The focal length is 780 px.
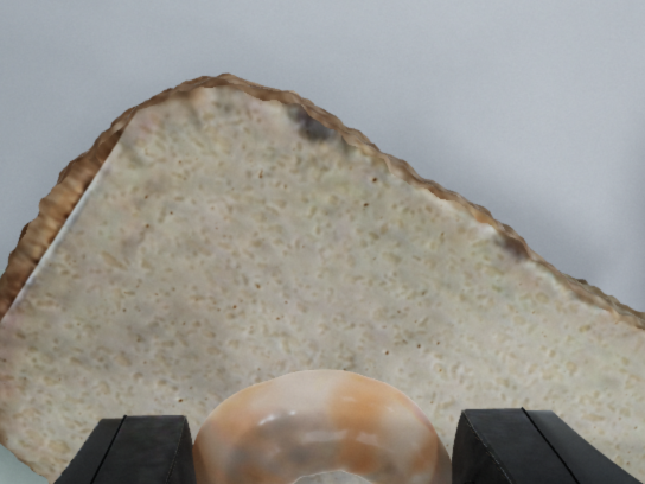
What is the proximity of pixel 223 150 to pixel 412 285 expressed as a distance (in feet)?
0.144

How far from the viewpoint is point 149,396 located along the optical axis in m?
0.151

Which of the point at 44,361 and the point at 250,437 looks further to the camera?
the point at 44,361

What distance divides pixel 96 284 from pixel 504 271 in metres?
0.077

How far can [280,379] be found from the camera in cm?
11.2

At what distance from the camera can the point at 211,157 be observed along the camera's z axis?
13.8 centimetres

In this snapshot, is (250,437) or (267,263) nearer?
(250,437)

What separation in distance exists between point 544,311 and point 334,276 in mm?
41

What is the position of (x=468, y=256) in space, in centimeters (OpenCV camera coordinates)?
(2.8, 0.3, 14.7)

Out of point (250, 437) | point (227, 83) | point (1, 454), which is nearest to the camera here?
point (250, 437)

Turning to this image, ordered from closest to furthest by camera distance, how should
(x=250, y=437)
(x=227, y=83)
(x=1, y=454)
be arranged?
(x=250, y=437) < (x=227, y=83) < (x=1, y=454)

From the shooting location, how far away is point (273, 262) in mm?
145

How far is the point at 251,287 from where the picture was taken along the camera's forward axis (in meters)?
0.145

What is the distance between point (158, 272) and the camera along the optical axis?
0.470 ft

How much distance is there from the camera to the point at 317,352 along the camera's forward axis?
150 millimetres

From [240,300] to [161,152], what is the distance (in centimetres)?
3.1

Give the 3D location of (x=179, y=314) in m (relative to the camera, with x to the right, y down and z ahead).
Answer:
(-0.027, 0.014, 0.146)

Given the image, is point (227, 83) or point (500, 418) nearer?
point (500, 418)

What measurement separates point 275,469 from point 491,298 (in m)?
0.060

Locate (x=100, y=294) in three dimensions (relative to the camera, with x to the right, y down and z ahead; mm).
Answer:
(-41, 10, 143)

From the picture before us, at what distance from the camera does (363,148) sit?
0.463 feet

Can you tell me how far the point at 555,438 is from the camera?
10.5cm

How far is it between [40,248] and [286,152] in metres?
0.048
